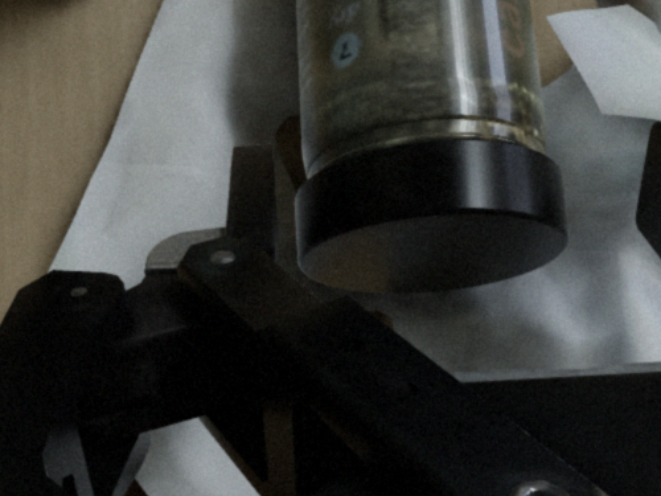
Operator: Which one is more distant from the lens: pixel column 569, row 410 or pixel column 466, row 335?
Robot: pixel column 466, row 335
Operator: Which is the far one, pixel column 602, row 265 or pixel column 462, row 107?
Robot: pixel column 602, row 265
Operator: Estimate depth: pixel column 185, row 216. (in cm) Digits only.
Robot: 18.7
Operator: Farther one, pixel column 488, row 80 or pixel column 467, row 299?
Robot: pixel column 467, row 299
